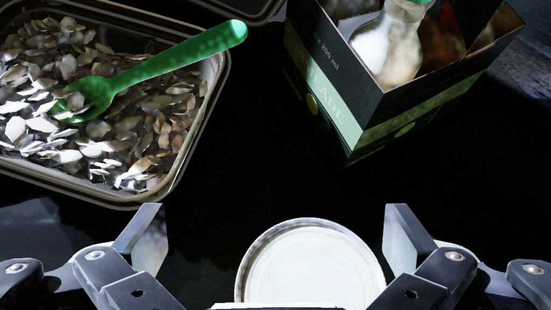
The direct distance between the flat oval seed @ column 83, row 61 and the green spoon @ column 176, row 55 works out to 8 cm.
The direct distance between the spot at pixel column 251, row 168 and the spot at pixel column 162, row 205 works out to 17 cm.
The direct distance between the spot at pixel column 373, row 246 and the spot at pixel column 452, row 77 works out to 13 cm.
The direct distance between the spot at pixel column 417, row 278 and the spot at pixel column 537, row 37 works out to 41 cm.
